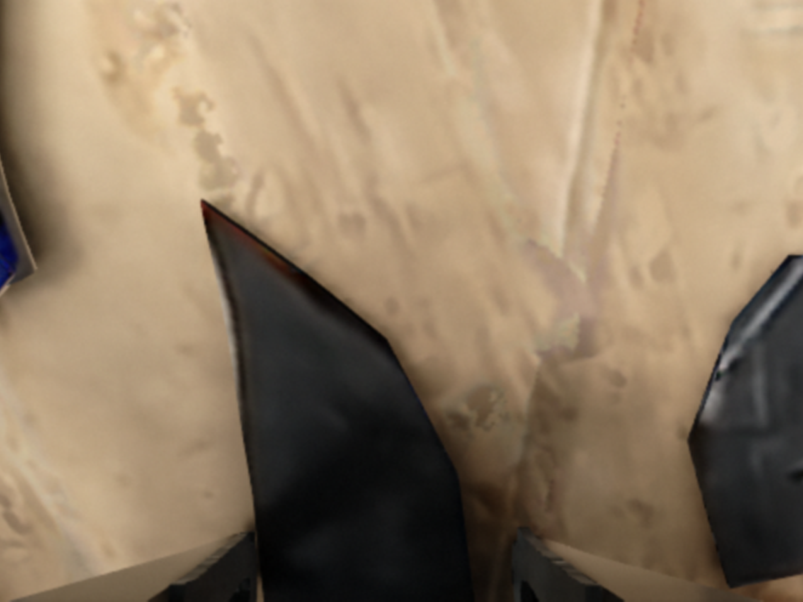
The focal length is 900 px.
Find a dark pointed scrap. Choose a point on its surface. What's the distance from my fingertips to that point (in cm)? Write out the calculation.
Where the fingertips would meet: at (385, 556), depth ≈ 20.6 cm
Dark pointed scrap: at (312, 381), depth ≈ 18.6 cm
Ahead = object depth − fingertip depth = 18.6 − 20.6 = -2.0 cm
Right of the fingertips ≈ -1.5 cm
Down from the fingertips ≈ -4.2 cm
Distance = √(ahead² + right² + down²) = √((-2.0)² + (-1.5)² + (-4.2)²) = 4.9 cm
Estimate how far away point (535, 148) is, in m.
0.170
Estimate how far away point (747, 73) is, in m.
0.165
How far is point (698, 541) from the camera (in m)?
0.207
